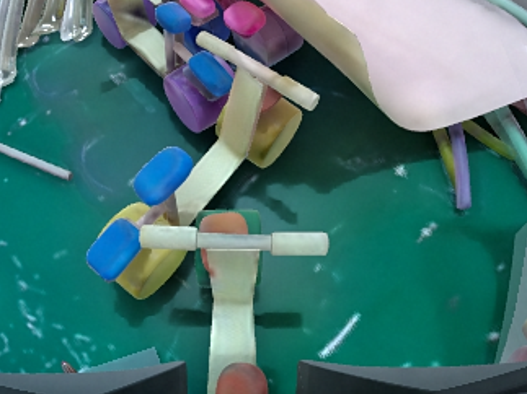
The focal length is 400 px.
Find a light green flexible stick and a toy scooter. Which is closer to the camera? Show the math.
Light green flexible stick: at (511, 8), depth: about 19.2 cm
Toy scooter: at (173, 175), depth: about 12.8 cm
Compare the depths: 12.8 < 19.2
Closer to the camera: toy scooter
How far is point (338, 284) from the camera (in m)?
0.166
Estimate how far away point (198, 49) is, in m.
0.208
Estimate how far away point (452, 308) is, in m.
0.158
